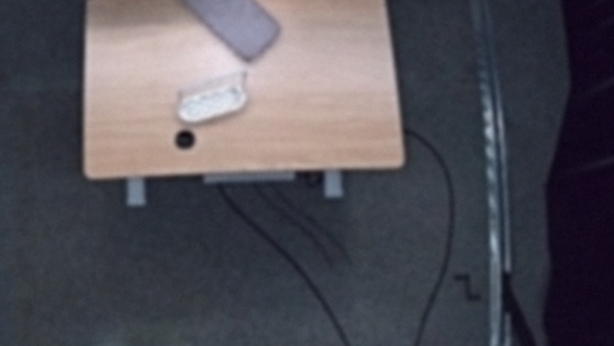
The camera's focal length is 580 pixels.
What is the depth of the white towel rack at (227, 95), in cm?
136.5
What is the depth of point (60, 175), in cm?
202.3
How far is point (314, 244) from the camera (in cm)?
202.6
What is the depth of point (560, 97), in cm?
208.1
